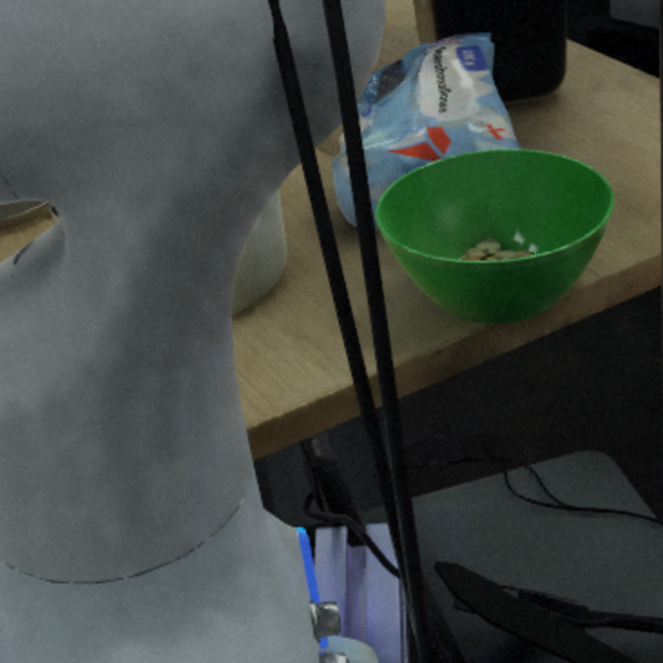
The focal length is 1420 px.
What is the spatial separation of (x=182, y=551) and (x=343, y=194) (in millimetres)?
568

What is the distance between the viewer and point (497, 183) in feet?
3.338

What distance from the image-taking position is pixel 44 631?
54.0cm

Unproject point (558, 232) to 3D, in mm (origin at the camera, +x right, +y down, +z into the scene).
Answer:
(159, -69, 998)

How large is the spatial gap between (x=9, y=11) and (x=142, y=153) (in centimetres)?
5.9

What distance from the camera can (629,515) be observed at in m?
0.818

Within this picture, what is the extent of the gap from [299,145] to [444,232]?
59.4 cm

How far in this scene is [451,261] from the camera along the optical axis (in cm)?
89.1

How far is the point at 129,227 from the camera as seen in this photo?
44.6 centimetres

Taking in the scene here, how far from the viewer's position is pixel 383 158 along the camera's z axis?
41.27 inches

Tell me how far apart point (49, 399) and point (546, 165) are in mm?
593

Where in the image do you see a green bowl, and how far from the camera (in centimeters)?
(462, 194), 101.9 centimeters

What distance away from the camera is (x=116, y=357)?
473 millimetres

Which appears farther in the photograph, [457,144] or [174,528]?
[457,144]

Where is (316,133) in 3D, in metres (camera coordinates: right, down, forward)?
(-0.005, -0.064, 0.453)

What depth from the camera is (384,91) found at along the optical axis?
1155 mm

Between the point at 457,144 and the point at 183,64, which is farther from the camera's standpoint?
the point at 457,144
